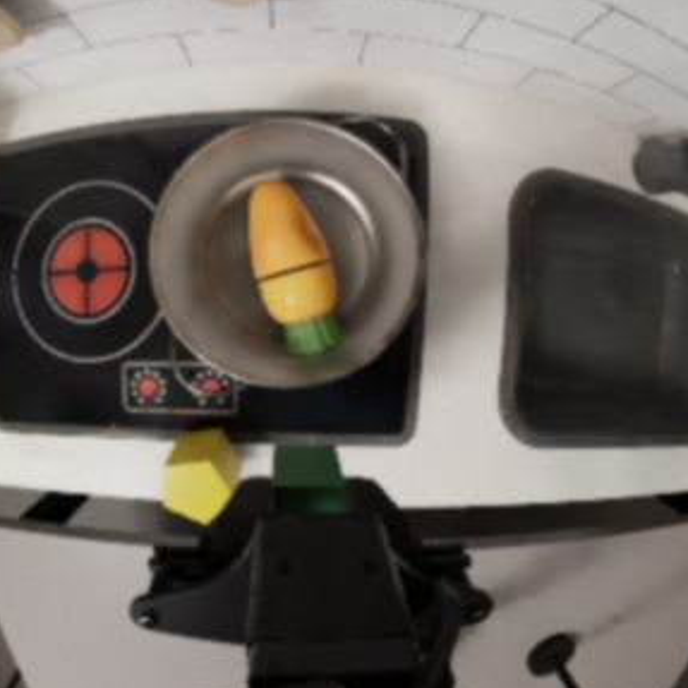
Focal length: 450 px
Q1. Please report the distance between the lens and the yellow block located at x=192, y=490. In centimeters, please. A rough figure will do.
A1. 21 centimeters

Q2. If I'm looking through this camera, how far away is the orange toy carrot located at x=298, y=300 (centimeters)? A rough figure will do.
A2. 20 centimeters

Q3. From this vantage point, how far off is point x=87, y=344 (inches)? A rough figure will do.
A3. 9 inches

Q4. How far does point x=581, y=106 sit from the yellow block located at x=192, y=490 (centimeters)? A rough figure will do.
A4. 34 centimeters

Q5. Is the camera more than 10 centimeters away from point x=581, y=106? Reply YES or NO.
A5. YES

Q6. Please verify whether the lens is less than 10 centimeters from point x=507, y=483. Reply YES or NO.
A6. NO

